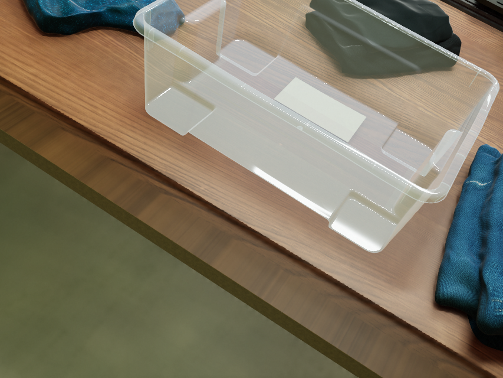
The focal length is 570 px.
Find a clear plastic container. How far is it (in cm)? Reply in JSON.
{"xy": [279, 71], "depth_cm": 84.2}
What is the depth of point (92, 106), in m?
0.714
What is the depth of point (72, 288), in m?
1.374
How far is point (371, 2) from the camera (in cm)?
93.2
